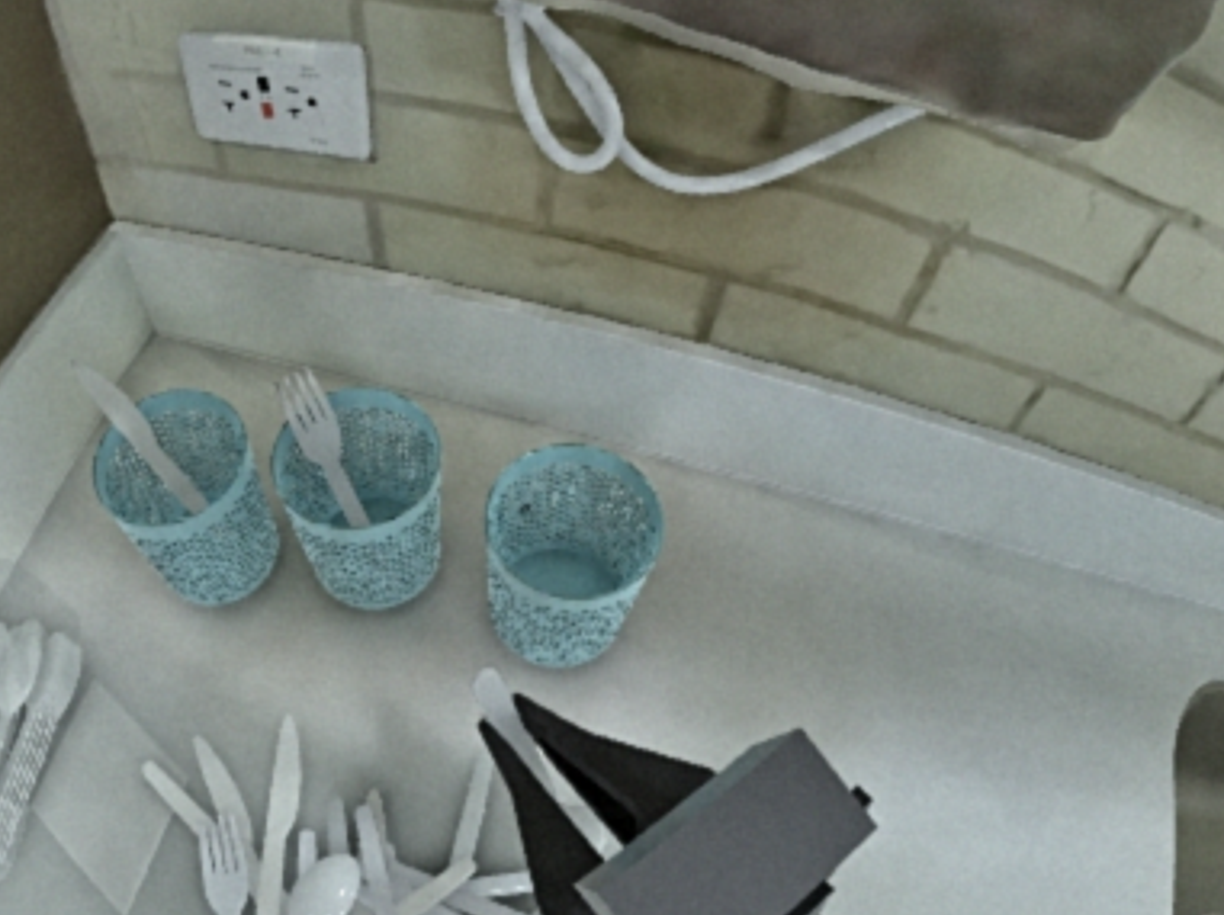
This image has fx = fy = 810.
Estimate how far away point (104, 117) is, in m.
0.442
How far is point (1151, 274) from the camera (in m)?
0.343
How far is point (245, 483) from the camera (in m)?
0.422
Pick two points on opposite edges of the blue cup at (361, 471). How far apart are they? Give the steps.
Real size ≈ 12.9 cm
Edge pixels: (325, 395), (418, 590)
Size in pixels = sqrt((418 - 325)^2 + (590 - 395)^2) = 216 px
